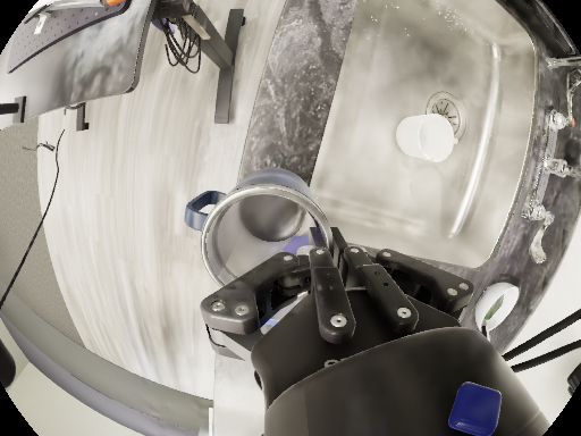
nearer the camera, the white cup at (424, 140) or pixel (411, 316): pixel (411, 316)
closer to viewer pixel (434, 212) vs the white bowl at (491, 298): the white bowl at (491, 298)
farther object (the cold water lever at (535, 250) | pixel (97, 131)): pixel (97, 131)
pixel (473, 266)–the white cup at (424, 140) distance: 27.1 centimetres
